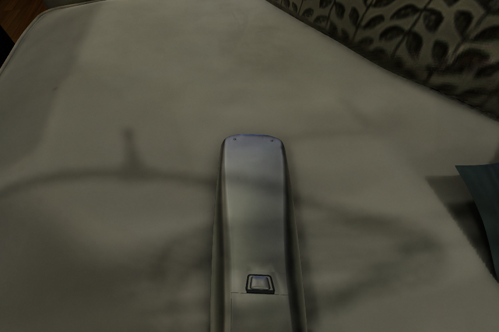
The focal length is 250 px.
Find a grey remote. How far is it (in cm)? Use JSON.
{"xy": [269, 265], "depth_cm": 11.8}
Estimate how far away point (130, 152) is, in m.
0.186
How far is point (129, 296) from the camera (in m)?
0.127
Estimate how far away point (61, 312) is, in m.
0.124
